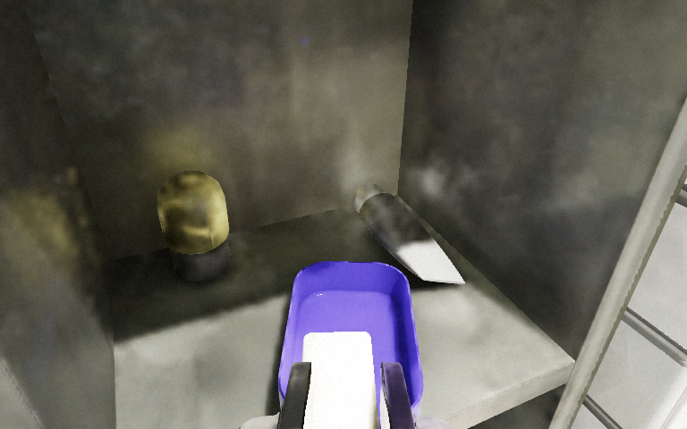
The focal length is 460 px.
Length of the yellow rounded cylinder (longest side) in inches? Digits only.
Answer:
2.9
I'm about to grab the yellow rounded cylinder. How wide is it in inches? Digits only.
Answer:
1.6
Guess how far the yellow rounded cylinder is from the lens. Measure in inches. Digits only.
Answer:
10.8
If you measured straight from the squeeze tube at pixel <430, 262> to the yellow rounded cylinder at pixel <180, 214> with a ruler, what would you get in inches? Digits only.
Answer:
6.3
